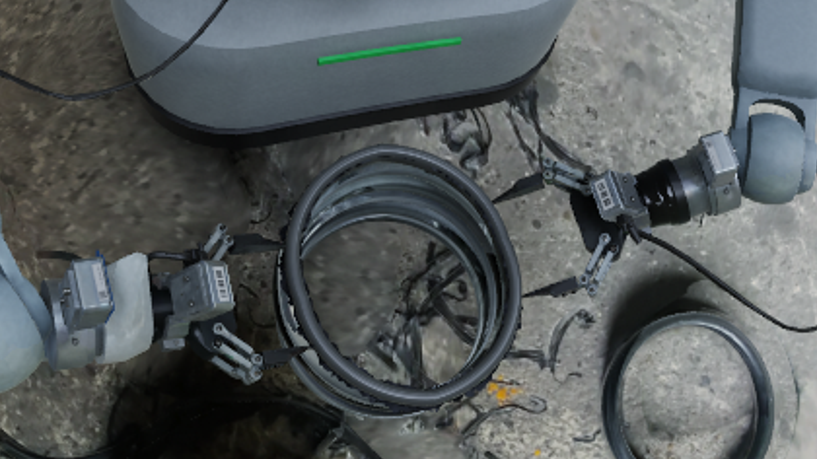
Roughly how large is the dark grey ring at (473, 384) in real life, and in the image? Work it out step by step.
Real span ≈ 26.8 cm
Opposite edges: (351, 154), (450, 402)
Span in pixels = √((450 - 351)² + (402 - 154)²) = 267 px
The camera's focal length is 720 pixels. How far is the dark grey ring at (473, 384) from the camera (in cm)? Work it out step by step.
Depth = focal length × real span / span in pixels = 720 × 26.8 / 267 = 72.3 cm
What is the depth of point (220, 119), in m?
0.78
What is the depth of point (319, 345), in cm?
66.3
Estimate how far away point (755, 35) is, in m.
0.62
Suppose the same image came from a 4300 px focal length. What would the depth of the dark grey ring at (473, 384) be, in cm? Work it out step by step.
Depth = focal length × real span / span in pixels = 4300 × 26.8 / 267 = 431.6 cm
